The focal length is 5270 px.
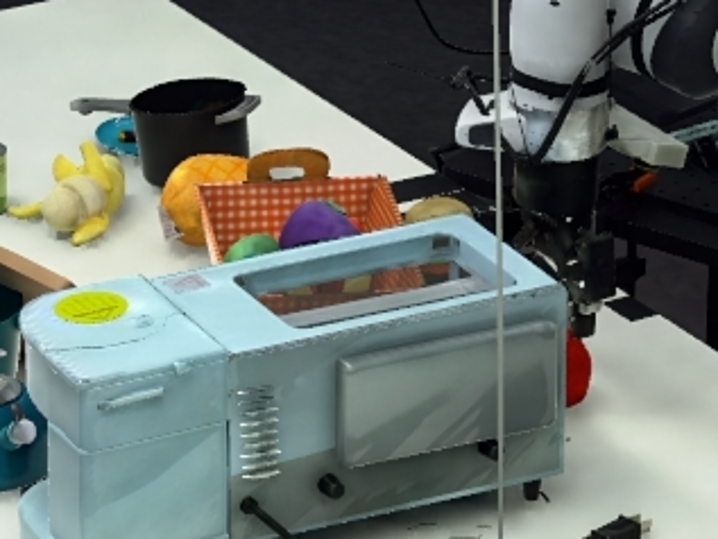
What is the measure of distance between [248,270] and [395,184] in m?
0.710

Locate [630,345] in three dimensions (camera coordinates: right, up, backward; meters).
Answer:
(0.248, -0.069, -4.823)

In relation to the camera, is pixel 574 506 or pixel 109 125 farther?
pixel 109 125

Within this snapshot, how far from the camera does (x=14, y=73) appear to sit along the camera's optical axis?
5419 millimetres

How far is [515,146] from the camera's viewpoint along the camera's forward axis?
458.0 centimetres

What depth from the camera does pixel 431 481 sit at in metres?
4.448

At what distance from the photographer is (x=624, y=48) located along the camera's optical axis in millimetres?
4580

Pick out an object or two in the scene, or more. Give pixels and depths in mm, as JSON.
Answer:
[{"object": "black pot", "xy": [198, 109], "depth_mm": 5192}, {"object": "light blue toaster oven", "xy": [272, 417], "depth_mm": 4349}]

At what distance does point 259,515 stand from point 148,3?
1.347 meters

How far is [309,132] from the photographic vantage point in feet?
17.323

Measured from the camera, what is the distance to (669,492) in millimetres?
4548

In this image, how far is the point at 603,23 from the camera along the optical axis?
4.543m

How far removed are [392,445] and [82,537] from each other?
0.276 m

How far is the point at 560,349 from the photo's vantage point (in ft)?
14.630

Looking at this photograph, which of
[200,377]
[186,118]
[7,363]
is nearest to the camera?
[200,377]

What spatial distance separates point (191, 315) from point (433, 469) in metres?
0.249

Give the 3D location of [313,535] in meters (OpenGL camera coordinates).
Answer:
(-0.038, -0.226, -4.467)

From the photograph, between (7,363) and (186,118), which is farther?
(186,118)
